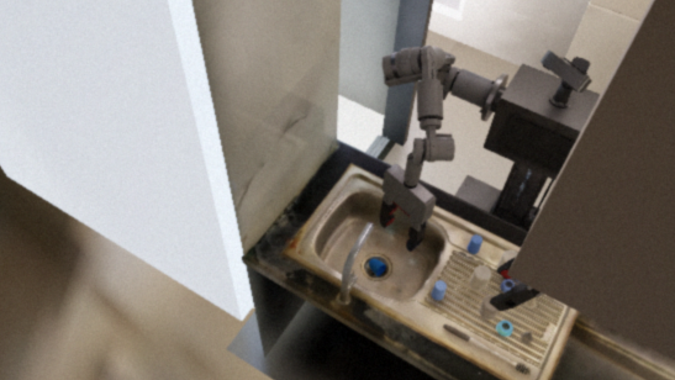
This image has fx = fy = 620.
Please verify whether the lens is less than 100 cm from the metallic tap at (351,280).
(1) Yes
(2) No
-> 2
Is the bottle brush at (525,369) or is the surface at (380,112) the farther one from the camera?
(1) the bottle brush at (525,369)
(2) the surface at (380,112)
-> 2
The surface at (600,52) vs the surface at (415,338), which is nearer the lens?
(1) the surface at (600,52)
(2) the surface at (415,338)
-> 2
Any idea how far the metallic tap at (351,280) is from the bottle brush at (525,369)?
(1) 58 cm
(2) 41 cm
-> 1
As seen in the photo, which lies farther from the camera: the surface at (462,132) or the surface at (584,56)?
(1) the surface at (462,132)
(2) the surface at (584,56)
-> 1
Estimate depth: the surface at (502,121).
(1) 199 cm
(2) 110 cm
-> 1
What's the depth to the surface at (322,169)?
(1) 72 cm
(2) 410 cm
(3) 128 cm
(4) 229 cm
-> 4
